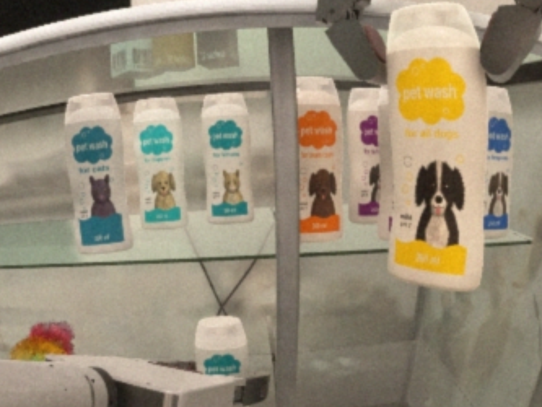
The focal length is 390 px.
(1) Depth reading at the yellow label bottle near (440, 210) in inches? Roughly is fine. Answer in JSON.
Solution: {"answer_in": 10}
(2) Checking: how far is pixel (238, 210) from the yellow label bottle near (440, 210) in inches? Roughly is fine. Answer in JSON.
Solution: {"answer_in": 15}
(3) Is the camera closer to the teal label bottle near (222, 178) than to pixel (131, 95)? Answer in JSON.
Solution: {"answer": true}
